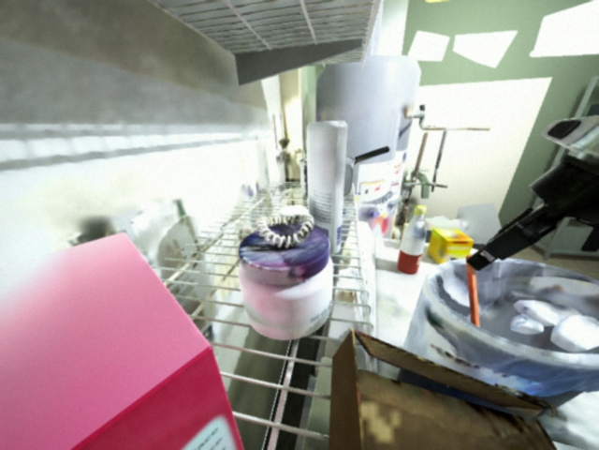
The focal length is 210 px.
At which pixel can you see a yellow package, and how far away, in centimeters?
[445,246], 76.4 centimeters

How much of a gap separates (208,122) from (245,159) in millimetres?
192

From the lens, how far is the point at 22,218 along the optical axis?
202mm

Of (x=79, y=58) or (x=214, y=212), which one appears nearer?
(x=79, y=58)

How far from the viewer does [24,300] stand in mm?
98

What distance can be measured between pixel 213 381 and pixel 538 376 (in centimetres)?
38.4

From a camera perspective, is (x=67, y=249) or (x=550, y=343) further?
(x=550, y=343)

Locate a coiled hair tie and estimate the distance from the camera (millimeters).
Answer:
[264, 225], 213 millimeters

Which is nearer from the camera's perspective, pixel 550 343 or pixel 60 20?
pixel 60 20

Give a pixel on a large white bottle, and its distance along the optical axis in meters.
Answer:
[324,170], 0.295 meters

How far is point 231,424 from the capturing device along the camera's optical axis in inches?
3.66

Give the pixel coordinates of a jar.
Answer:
(289,321)

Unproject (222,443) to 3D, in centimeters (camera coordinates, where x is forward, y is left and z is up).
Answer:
(9.2, 3.4, -9.6)

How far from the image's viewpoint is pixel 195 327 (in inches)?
3.18

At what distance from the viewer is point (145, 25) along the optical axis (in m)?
0.312

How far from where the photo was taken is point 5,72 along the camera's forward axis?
0.612 feet

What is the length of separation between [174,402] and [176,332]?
0.021 meters

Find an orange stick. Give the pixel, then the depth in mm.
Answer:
(470, 272), 343 mm

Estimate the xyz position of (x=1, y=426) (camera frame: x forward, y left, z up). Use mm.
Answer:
(55, 79, -53)

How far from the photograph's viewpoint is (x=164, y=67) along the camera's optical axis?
34.7cm

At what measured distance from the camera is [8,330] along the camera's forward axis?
82mm

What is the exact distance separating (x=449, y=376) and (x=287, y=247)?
6.65 inches
